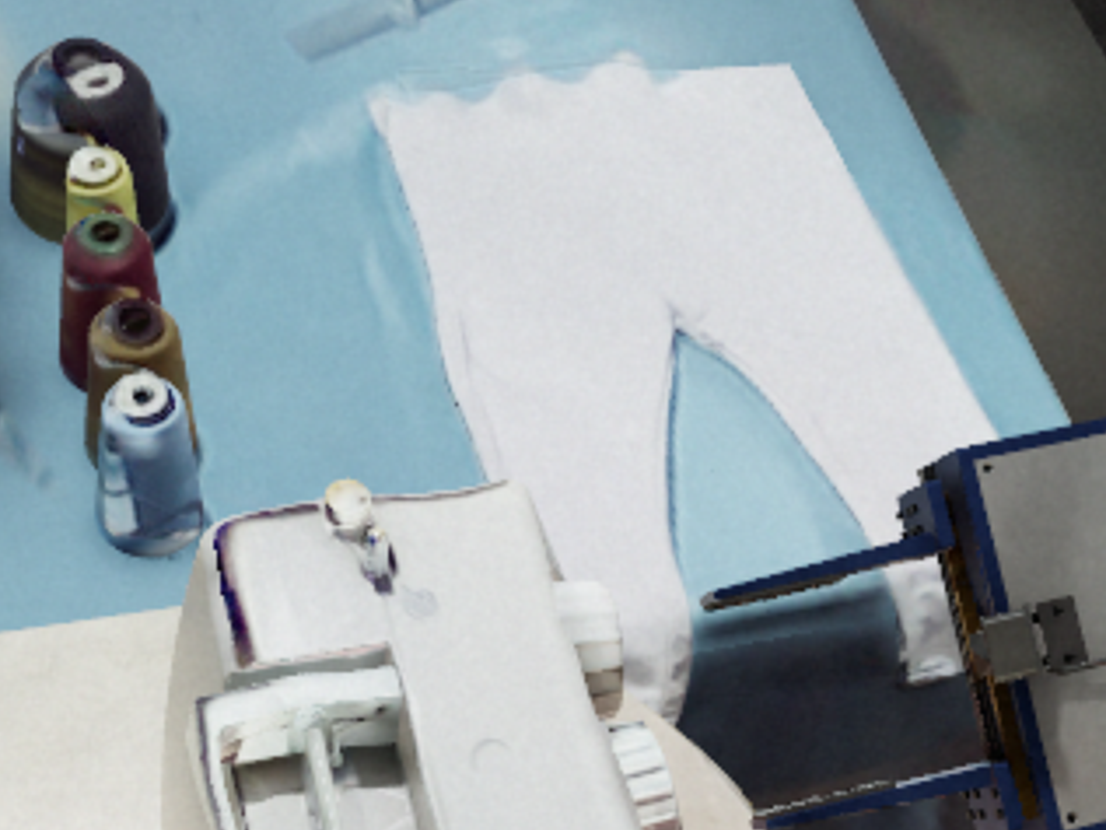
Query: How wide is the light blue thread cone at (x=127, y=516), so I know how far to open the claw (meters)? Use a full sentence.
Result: The breadth of the light blue thread cone at (x=127, y=516) is about 0.049 m.
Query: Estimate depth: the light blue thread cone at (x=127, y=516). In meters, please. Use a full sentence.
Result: The distance between the camera and the light blue thread cone at (x=127, y=516) comes out to 1.097 m.
